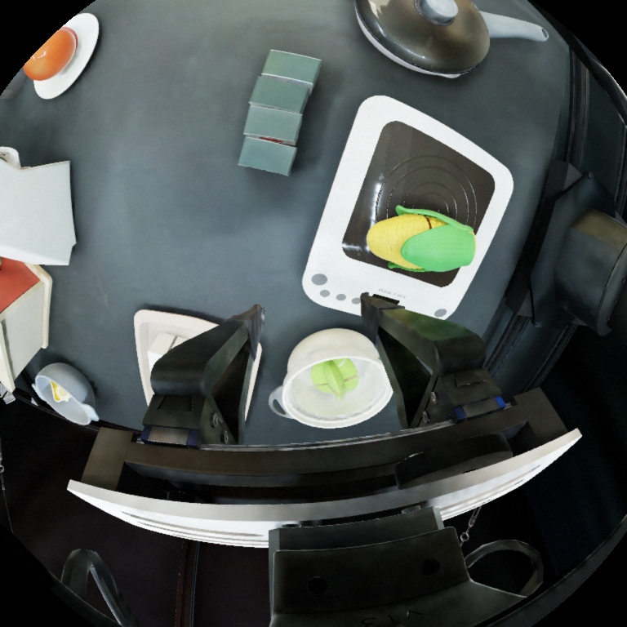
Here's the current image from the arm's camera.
Prompt: Taking the point at (366, 62) as the reference, how far behind it is the point at (79, 239) in depth in inches?
Response: Something like 2.2 inches.

Prompt: the depth at the blue-grey pot @ (61, 374) in inches?
Response: Close to 10.0 inches.

Prompt: Based on this photo, what's the distance between the point at (331, 318) and the green block @ (265, 119) in inches?
Response: approx 7.6 inches

Prompt: From this vantage point, how far off is the green block @ (265, 119) in inches?
Response: I'd say 5.4 inches.

Prompt: Tell me how far into the scene the point at (465, 283) sits, measured from the camera. [inches]
Response: It's 8.5 inches away.

Prompt: Please give distance of the blue-grey pot @ (61, 374) from the point at (336, 162). [inches]
Response: ~17.7 inches

Prompt: how far is the point at (79, 239) from the point at (465, 283) in real life
[inches]
Response: Estimated: 15.7 inches.

